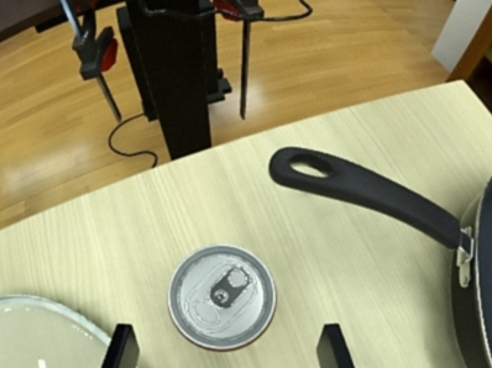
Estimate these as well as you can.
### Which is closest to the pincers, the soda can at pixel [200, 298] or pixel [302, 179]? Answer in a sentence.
It's the soda can at pixel [200, 298] that's closer.

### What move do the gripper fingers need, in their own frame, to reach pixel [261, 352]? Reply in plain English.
29 millimeters to the right, 93 millimeters down and 48 millimeters forward, relative to the hand.

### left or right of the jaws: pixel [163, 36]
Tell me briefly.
My answer: left.

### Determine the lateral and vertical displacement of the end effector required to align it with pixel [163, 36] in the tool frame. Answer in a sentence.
Aligning the claw with pixel [163, 36] in the gripper frame takes 90 millimeters to the left and 168 millimeters up.

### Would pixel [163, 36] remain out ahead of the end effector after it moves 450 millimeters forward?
No

